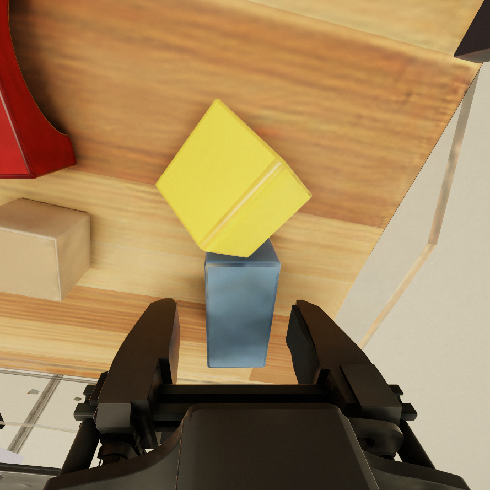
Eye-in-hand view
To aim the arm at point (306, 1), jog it 0.8 inches to the right and 4.4 inches up.
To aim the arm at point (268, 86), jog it 0.4 inches to the right and 3.5 inches up.
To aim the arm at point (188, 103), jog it 0.7 inches to the left and 3.3 inches up.
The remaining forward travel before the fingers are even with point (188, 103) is 0.9 inches.
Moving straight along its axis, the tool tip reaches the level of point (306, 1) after 0.8 inches.
